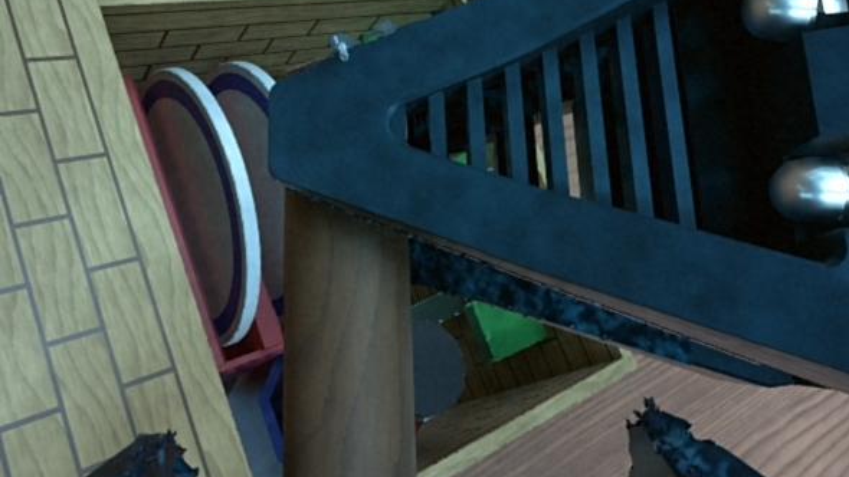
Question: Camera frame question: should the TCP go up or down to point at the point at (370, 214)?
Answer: up

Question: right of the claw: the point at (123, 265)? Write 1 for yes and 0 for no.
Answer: 0

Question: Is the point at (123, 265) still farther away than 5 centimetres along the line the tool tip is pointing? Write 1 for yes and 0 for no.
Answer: 1

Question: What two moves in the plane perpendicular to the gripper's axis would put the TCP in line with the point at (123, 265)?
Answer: 8.1 centimetres left, 3.6 centimetres down

